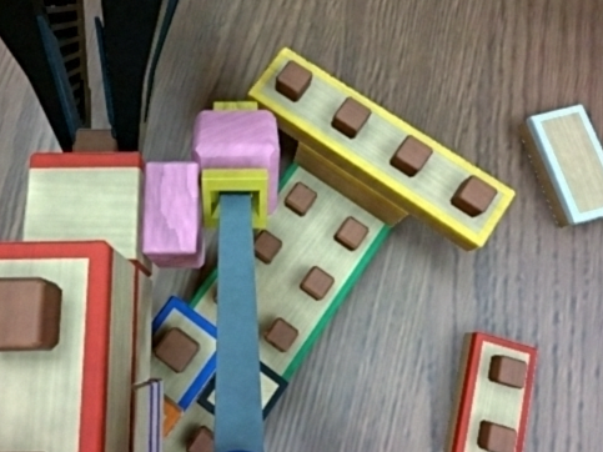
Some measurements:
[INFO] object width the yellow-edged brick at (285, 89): 34 millimeters
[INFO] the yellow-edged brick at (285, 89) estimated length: 127 millimeters
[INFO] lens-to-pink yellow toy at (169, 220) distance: 150 millimeters
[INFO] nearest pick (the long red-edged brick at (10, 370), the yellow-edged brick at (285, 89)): the long red-edged brick
